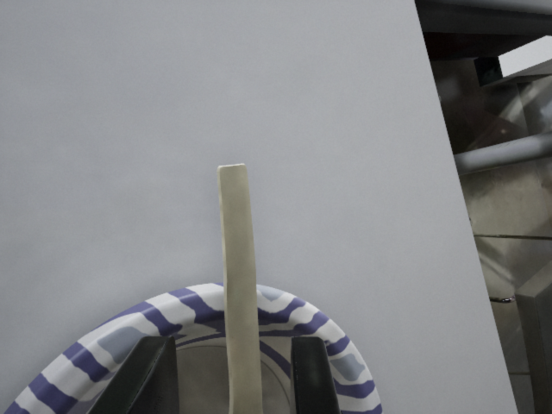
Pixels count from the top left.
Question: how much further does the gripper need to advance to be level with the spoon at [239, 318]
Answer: 4.3 cm forward.

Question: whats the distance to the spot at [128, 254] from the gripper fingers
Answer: The fingertips are 8.2 cm from the spot at [128, 254].

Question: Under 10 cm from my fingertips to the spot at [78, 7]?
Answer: No

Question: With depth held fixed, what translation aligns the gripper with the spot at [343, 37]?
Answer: Jog 4.9 cm right and 10.9 cm up.

